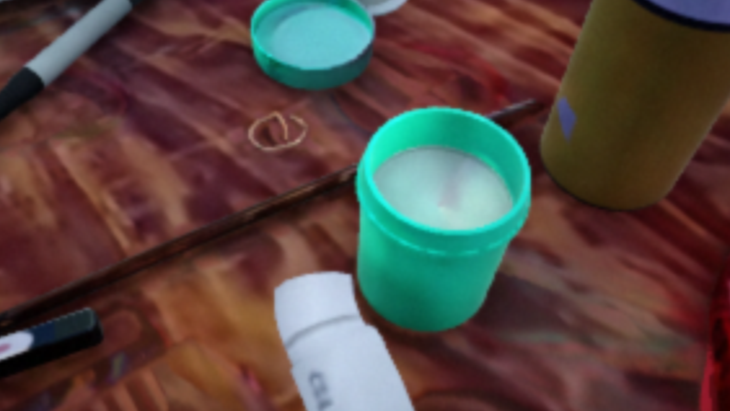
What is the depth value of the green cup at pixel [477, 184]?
11.6 inches.

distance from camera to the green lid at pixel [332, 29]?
16.2 inches.

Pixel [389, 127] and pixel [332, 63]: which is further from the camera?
Pixel [332, 63].

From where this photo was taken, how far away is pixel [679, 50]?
11.0 inches.

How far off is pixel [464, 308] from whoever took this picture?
11.9 inches.

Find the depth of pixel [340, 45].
15.9 inches.

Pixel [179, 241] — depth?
12.6 inches.

